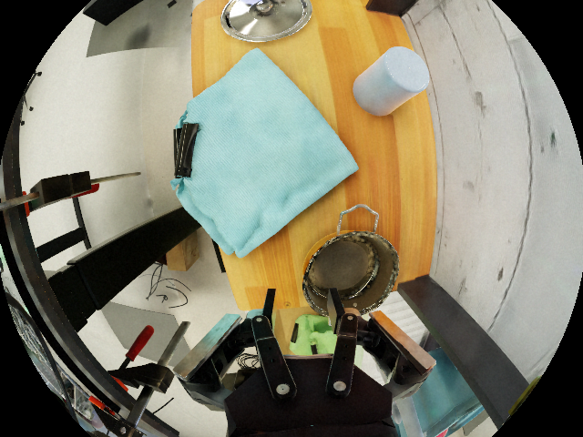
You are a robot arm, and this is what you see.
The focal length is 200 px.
Going straight from the spot at (x=317, y=208) to the metal pot located at (x=353, y=277) covers 0.089 meters.
Between the turquoise cloth located at (x=259, y=131) and the metal pot located at (x=353, y=277), the one more in the foreground is the turquoise cloth.
The spot at (x=408, y=257) lies at roughly 0.207 meters from the camera.
As far as I can tell, the spot at (x=317, y=208) is 0.194 meters from the camera.
The Euclidean distance from the turquoise cloth located at (x=259, y=131) to the spot at (x=122, y=175) measures 0.187 meters.
Of the spot at (x=207, y=214) and the spot at (x=79, y=229), the camera is farther from the spot at (x=79, y=229).
